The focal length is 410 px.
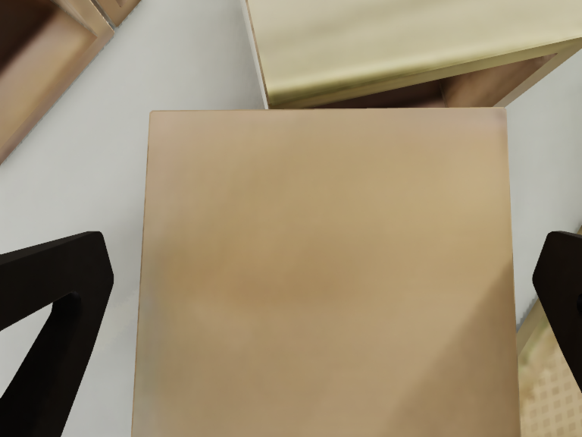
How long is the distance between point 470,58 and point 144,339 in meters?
0.103

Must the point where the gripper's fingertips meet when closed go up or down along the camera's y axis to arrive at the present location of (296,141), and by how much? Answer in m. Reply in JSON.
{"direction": "up", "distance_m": 0.027}

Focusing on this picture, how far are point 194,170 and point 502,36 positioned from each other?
83mm

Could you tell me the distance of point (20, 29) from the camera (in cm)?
18.7

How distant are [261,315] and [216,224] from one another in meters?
0.024

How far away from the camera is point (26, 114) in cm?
18.3

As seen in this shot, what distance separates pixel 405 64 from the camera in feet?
0.332

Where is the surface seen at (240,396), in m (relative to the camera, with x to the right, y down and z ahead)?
(-0.011, 0.040, 0.092)

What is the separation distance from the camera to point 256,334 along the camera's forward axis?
0.093 m

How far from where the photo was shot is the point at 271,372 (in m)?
0.092

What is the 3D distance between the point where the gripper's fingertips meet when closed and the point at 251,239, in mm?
17

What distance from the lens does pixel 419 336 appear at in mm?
93

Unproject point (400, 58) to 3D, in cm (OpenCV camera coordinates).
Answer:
(2.7, -4.0, 10.2)

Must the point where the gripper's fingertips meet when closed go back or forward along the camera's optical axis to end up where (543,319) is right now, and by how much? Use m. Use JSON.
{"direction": "forward", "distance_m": 0.074}

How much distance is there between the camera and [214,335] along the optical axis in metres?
0.093

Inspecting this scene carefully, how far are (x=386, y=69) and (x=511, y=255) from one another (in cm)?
5.3

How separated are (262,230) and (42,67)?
156mm

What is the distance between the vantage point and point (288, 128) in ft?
0.324

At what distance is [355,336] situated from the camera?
9.3 centimetres

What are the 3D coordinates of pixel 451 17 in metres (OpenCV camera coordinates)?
(0.040, -0.050, 0.103)

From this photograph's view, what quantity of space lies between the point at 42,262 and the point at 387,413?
7.6cm

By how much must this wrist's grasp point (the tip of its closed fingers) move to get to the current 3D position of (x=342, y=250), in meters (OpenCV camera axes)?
(0.004, -0.001, 0.001)
